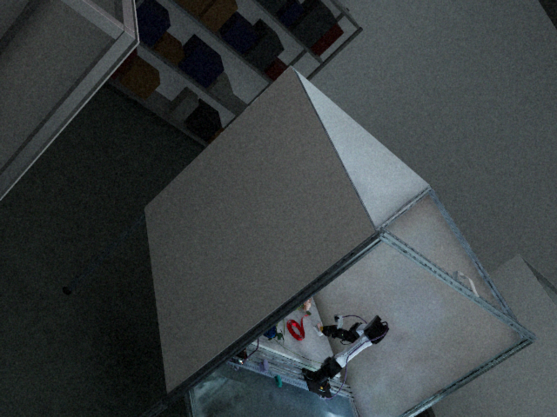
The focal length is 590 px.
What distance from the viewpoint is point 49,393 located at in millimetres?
2735

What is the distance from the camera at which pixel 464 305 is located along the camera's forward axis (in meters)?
2.96

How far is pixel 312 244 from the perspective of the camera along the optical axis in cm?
206.3

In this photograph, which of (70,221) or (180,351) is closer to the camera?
(180,351)

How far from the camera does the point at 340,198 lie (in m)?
2.06

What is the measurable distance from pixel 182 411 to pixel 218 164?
4.892 ft

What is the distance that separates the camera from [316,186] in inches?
85.62

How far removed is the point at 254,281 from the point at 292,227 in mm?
248

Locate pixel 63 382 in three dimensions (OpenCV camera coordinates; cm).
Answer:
(-102.7, 83.6, 283.4)

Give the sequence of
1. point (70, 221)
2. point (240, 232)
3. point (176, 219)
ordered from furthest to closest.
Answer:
point (70, 221), point (176, 219), point (240, 232)

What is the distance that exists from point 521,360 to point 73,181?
310.6cm

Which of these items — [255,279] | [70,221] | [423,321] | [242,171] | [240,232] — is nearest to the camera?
[255,279]

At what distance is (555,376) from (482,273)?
1.09 m

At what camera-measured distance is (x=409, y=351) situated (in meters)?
3.06

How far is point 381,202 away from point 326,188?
52.31 inches

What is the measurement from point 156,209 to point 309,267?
113.8 centimetres

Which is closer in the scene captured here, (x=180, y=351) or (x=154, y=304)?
(x=180, y=351)

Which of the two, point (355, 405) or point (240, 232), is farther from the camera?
point (355, 405)

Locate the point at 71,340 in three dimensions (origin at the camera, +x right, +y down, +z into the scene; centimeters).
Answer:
(-106.2, 67.7, 304.0)

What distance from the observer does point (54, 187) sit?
12.280ft

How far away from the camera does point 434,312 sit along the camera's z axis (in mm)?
3059

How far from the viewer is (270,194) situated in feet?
7.68

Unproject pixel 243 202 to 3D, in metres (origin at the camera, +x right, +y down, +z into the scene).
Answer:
(-0.145, -0.023, 2.438)
